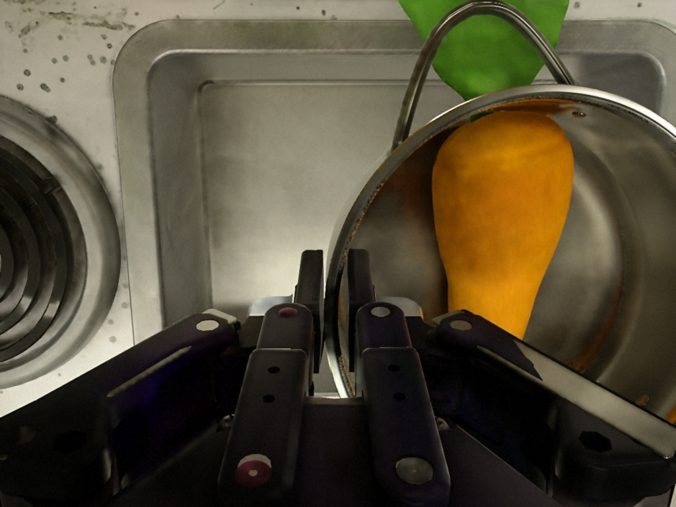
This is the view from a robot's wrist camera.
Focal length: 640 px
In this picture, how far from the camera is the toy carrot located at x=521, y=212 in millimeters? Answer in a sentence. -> Relative to the camera, the toy carrot located at x=521, y=212 sits at a depth of 197mm.
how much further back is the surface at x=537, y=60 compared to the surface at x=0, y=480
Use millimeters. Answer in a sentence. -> The camera's distance to the surface at x=537, y=60 is greater than its distance to the surface at x=0, y=480 by 102mm.
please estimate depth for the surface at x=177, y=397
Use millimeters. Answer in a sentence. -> The picture puts the surface at x=177, y=397 at a depth of 145mm.
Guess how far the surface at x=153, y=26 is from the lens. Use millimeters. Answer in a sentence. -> The depth of the surface at x=153, y=26 is 269mm.
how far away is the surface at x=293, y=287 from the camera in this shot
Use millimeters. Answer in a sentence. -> The range from the camera to the surface at x=293, y=287 is 370mm.
